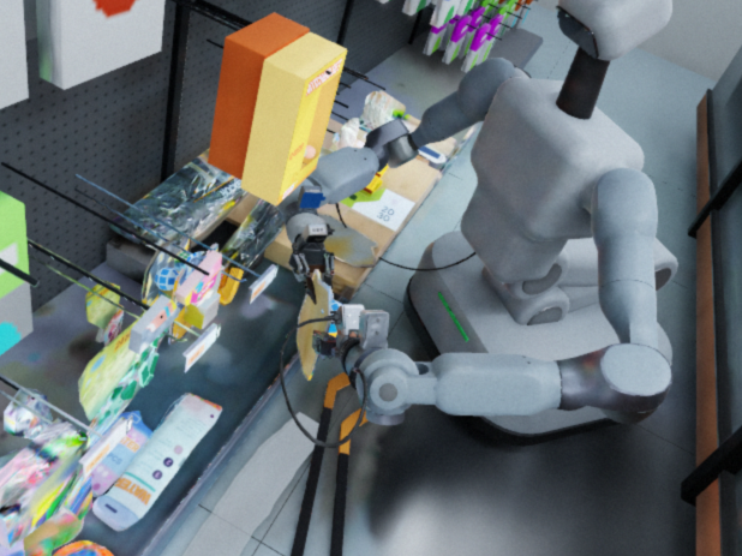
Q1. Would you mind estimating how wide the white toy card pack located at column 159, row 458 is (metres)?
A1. 0.08 m

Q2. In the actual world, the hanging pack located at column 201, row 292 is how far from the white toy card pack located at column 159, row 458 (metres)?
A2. 0.34 m

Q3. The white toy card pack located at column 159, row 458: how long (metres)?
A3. 0.28 m

